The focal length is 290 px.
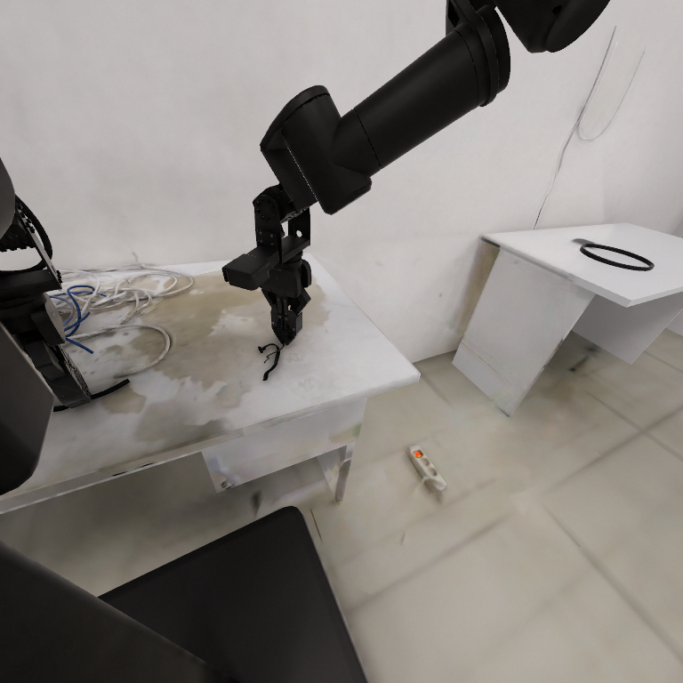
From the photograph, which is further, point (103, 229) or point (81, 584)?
point (81, 584)

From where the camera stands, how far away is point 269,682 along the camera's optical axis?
531 mm

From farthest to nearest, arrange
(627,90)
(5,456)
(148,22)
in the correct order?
(627,90)
(148,22)
(5,456)

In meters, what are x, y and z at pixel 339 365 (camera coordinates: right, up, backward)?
(-0.004, -0.044, -0.552)

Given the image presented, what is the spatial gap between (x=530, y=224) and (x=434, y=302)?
23.13 inches

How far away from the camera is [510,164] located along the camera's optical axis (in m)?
1.150

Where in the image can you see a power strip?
(414, 453)

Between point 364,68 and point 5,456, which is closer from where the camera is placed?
point 5,456

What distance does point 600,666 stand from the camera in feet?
2.534

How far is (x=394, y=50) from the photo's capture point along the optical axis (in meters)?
0.753

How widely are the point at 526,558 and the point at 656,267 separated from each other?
3.978 feet

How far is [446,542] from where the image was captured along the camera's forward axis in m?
0.972

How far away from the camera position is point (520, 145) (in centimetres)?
111.9

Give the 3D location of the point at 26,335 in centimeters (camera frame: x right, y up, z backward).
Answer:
(-37.7, 0.7, -35.0)

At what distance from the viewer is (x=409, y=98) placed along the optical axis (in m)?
0.316

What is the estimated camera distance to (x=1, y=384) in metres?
0.097

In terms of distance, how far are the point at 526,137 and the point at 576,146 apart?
1.092ft

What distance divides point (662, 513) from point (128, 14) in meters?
2.118
